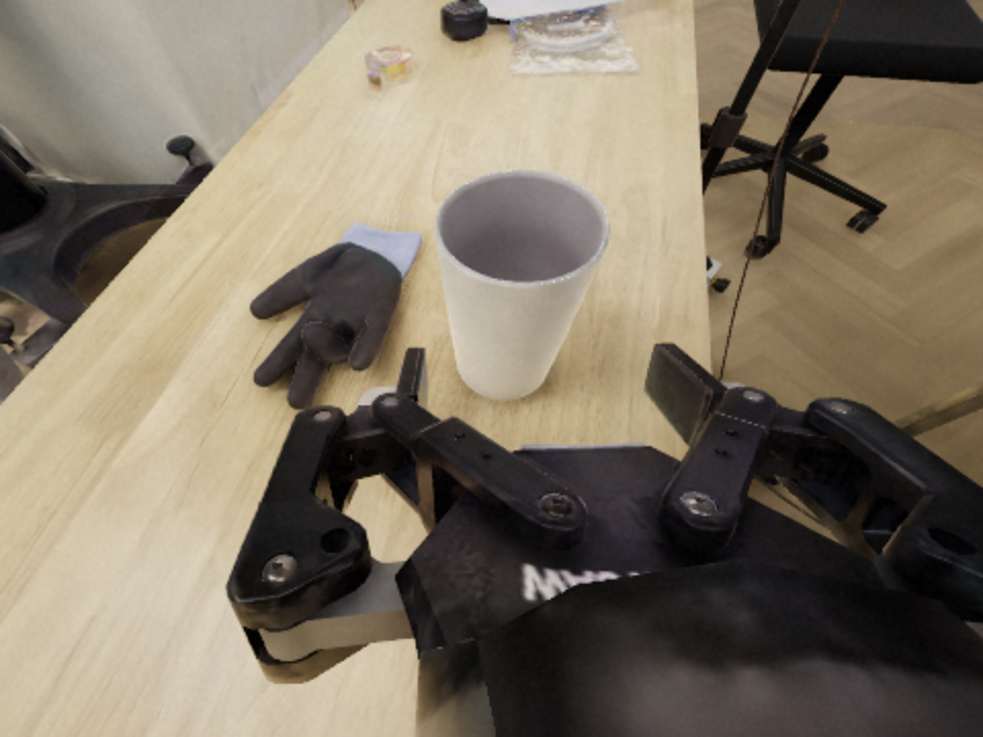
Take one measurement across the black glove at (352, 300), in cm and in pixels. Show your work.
Real span ~ 17.1 cm
Endpoints: (254, 374), (417, 253)
Span in pixels = sqrt((417 - 254)**2 + (374 - 253)**2) = 203 px
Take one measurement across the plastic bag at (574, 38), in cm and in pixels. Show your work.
Real span ~ 15.3 cm
Endpoints: (510, 40), (624, 37)
Span in pixels = sqrt((624 - 510)**2 + (40 - 37)**2) = 114 px
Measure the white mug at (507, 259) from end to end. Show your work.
Real span ~ 12.7 cm
Endpoints: (458, 369), (548, 172)
Span in pixels = sqrt((548 - 458)**2 + (369 - 172)**2) = 217 px
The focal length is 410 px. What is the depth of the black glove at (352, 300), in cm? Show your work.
Distance from the camera = focal length * real span / span in pixels = 410 * 17.1 / 203 = 34.5 cm
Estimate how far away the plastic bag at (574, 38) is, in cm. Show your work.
Distance from the camera = focal length * real span / span in pixels = 410 * 15.3 / 114 = 55.0 cm
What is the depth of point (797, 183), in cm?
140.2
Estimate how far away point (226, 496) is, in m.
0.269
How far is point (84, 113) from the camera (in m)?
1.302
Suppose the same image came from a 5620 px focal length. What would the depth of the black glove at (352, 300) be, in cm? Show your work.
Distance from the camera = focal length * real span / span in pixels = 5620 * 17.1 / 203 = 473.4 cm
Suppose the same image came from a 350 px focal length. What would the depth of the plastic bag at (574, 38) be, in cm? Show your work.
Distance from the camera = focal length * real span / span in pixels = 350 * 15.3 / 114 = 47.0 cm
